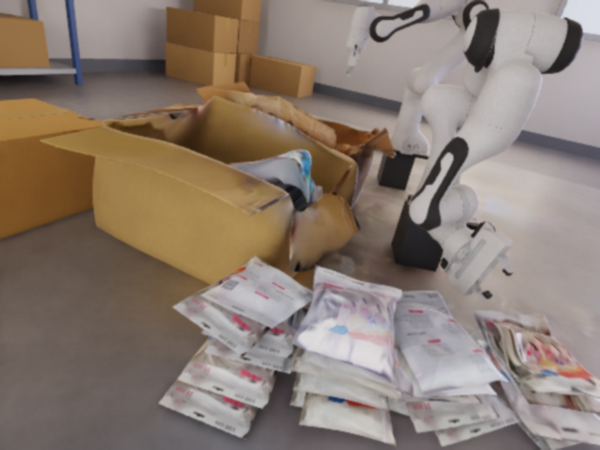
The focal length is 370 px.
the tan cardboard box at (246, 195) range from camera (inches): 30.2
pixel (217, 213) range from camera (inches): 37.3
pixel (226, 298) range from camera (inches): 27.1
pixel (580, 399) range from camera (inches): 28.5
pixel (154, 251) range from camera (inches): 42.6
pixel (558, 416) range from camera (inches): 28.1
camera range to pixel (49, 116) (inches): 47.3
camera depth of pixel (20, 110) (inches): 47.5
